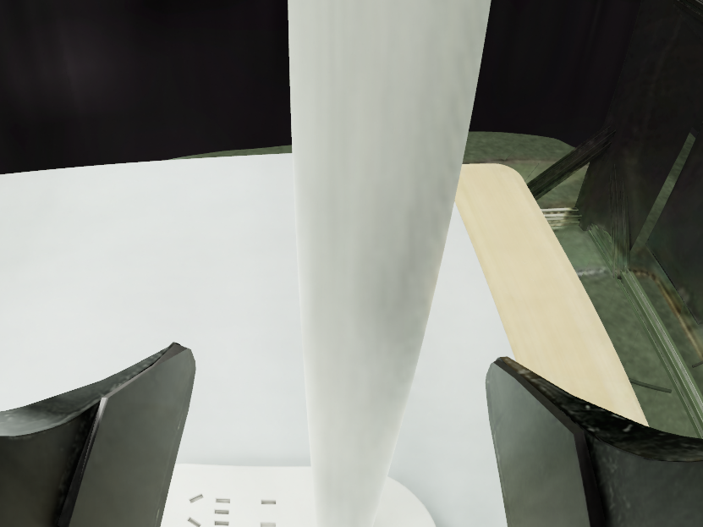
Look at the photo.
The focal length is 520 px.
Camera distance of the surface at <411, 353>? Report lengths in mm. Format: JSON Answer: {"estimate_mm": 83}
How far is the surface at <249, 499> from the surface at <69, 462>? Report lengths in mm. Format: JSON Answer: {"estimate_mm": 185}
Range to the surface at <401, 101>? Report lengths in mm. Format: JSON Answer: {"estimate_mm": 47}
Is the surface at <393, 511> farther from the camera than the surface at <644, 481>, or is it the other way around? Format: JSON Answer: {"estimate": "surface at <393, 511>"}
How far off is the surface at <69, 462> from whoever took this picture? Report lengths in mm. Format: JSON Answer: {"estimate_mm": 80}
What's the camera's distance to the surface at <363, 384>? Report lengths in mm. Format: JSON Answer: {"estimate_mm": 84}
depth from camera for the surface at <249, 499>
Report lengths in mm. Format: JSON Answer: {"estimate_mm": 244}
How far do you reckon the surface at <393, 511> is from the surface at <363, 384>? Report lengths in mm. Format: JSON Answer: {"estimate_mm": 192}
